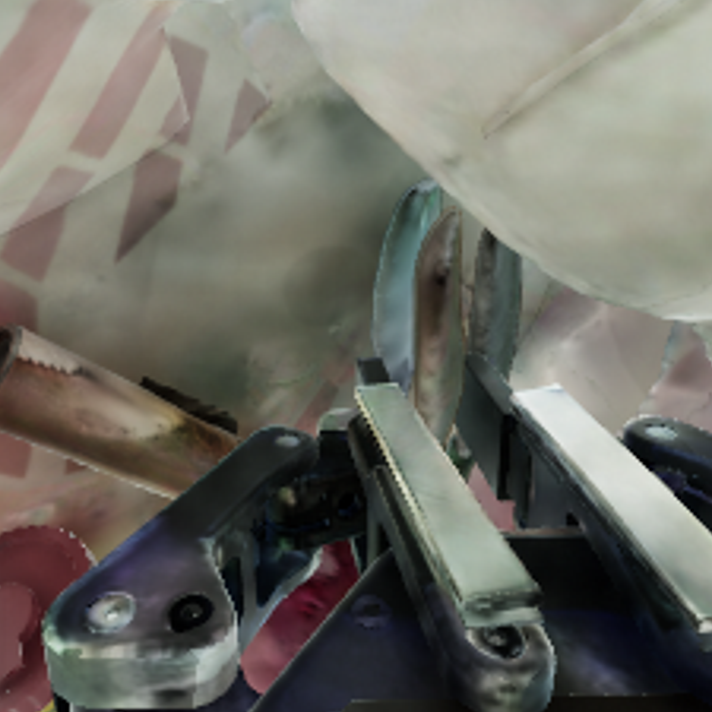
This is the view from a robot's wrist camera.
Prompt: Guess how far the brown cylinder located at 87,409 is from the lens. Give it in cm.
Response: It's about 14.8 centimetres away.

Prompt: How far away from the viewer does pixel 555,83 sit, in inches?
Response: Pixel 555,83 sits about 3.3 inches away.

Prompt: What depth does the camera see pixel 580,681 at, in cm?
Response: The camera is 7.7 centimetres from pixel 580,681.

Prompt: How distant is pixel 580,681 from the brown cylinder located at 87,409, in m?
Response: Looks like 0.119 metres.

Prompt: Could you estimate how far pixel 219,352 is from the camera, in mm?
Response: Roughly 190 millimetres.

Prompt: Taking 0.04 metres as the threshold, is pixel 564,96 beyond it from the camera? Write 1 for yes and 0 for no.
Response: 1

